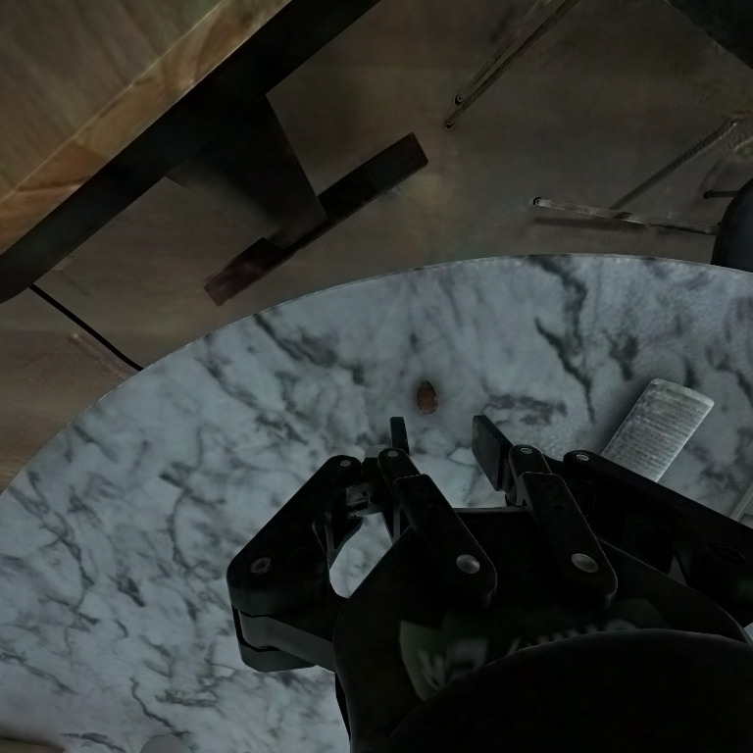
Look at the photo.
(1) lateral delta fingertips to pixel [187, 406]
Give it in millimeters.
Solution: left 152 mm
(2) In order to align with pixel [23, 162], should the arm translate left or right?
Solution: left
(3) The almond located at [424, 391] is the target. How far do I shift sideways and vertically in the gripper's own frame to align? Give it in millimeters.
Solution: left 4 mm / up 15 mm
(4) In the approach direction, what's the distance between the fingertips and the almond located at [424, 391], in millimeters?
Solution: approximately 22 mm
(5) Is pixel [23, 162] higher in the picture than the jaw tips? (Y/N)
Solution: Y
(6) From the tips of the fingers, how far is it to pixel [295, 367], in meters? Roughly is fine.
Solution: approximately 0.09 m
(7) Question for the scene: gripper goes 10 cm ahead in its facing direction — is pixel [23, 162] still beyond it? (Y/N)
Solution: N
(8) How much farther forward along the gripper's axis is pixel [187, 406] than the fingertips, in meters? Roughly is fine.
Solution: approximately 0.03 m
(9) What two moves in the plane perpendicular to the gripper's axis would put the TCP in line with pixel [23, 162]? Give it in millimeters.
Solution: left 245 mm / up 148 mm
